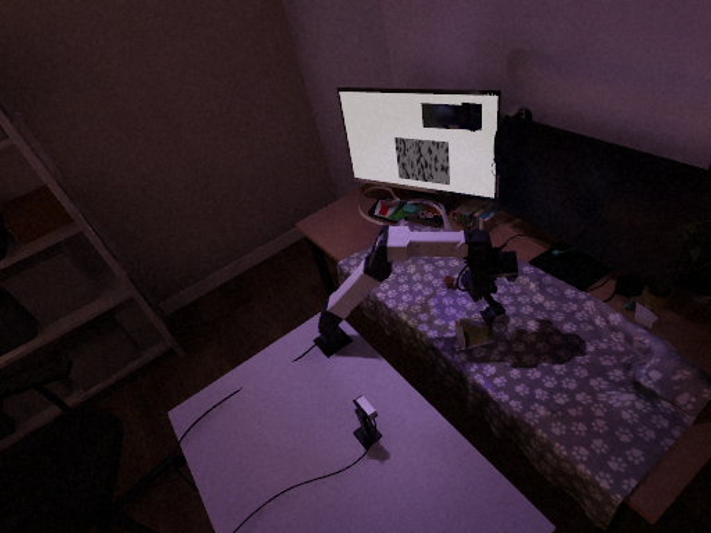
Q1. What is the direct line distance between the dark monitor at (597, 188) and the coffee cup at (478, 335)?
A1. 1.7 feet

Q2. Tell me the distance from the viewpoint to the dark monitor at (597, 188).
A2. 3.9 feet

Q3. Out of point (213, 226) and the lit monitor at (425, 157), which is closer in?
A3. the lit monitor at (425, 157)

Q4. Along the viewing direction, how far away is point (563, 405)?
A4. 3.7 feet

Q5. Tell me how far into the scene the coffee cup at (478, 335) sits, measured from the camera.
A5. 4.1 feet

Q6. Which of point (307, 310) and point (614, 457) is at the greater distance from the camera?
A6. point (307, 310)

